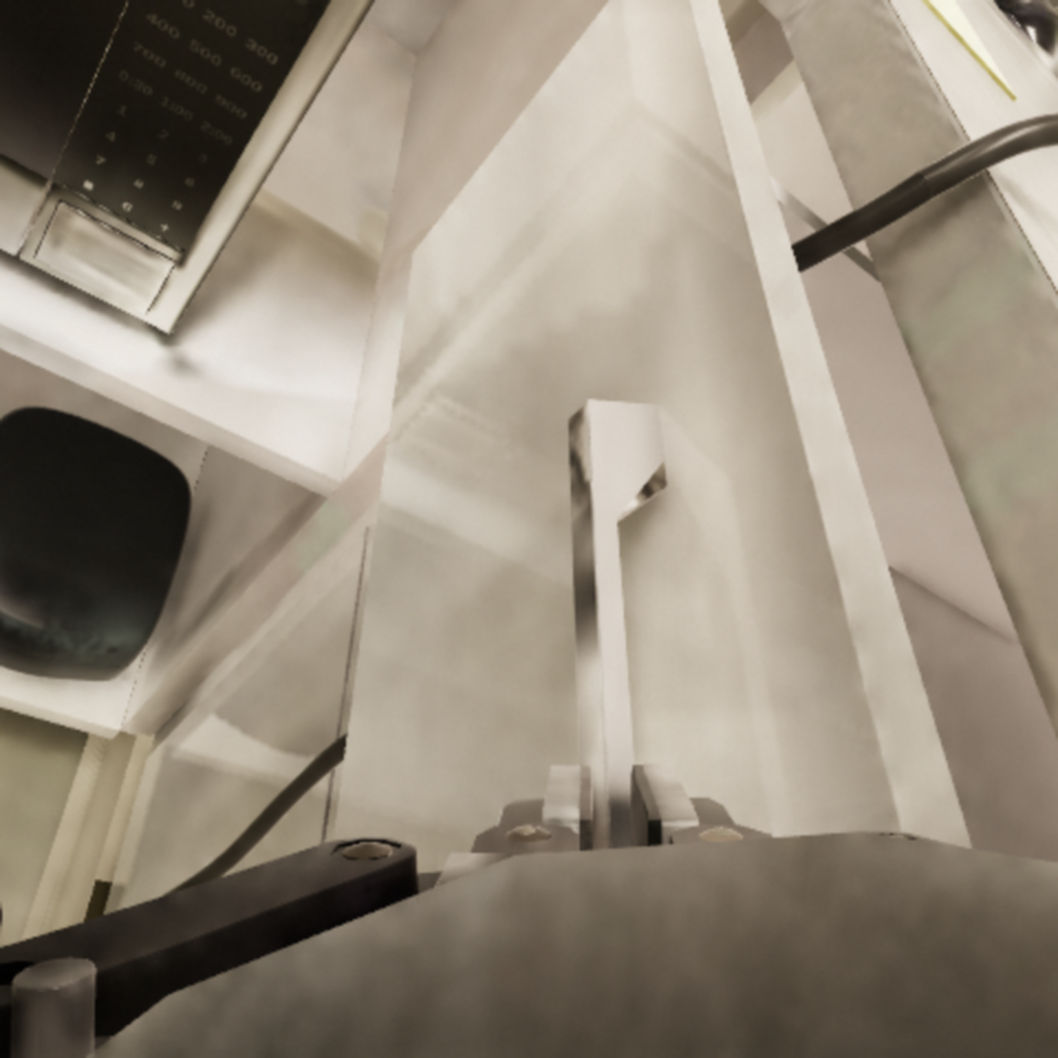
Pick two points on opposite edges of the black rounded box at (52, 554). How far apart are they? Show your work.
True size ≈ 24.4 cm
Edges: (7, 669), (105, 425)
Size in the image = √((105 − 7)² + (669 − 425)²) = 263 px
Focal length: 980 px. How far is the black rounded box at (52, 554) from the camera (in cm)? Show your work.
Distance from the camera = focal length × true size ÷ size in the image = 980 × 24.4 ÷ 263 = 90.9 cm
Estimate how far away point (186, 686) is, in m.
0.82
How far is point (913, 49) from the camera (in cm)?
31.9
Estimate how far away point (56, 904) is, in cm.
84.6
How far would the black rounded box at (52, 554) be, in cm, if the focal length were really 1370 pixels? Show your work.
Distance from the camera = focal length × true size ÷ size in the image = 1370 × 24.4 ÷ 263 = 127.1 cm
